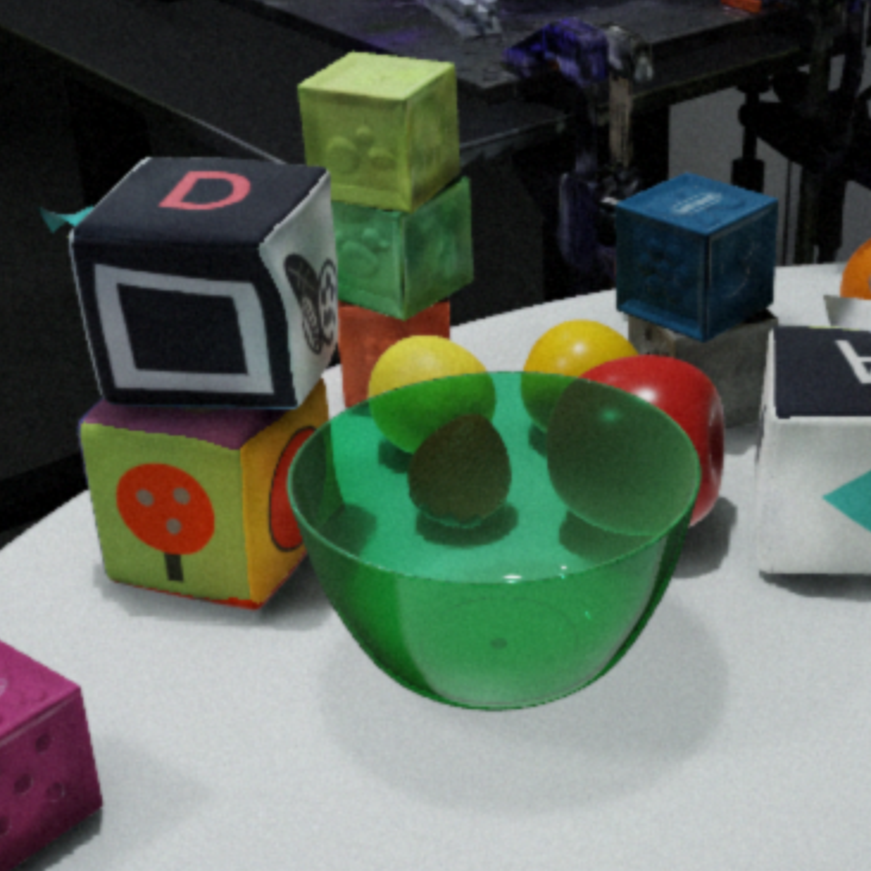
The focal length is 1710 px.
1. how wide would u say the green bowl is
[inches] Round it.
6
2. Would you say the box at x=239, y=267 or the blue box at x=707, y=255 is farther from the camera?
blue box
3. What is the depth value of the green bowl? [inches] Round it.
28
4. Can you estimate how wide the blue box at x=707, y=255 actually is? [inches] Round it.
3
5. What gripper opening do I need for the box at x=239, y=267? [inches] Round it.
4
